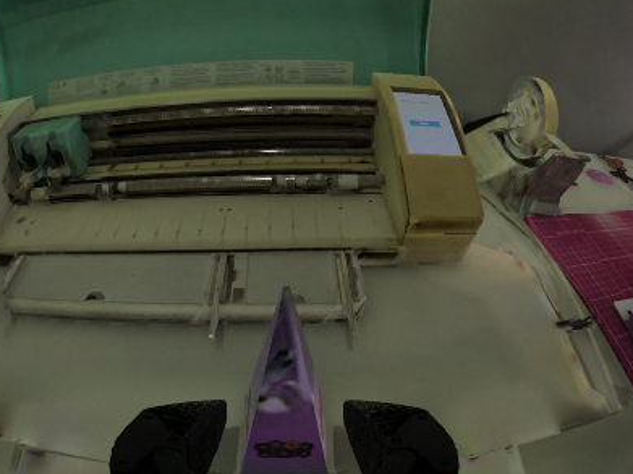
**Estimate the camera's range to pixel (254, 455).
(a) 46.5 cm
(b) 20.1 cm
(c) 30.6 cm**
b

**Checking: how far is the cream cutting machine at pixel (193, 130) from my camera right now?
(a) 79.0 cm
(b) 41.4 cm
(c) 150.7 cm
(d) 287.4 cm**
b

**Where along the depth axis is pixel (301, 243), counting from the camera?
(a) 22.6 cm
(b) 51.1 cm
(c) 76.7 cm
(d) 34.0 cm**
d

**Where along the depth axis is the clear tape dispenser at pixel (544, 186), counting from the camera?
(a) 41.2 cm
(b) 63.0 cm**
a

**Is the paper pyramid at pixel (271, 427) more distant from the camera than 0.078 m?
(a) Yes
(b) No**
a

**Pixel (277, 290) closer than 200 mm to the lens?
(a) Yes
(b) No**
b

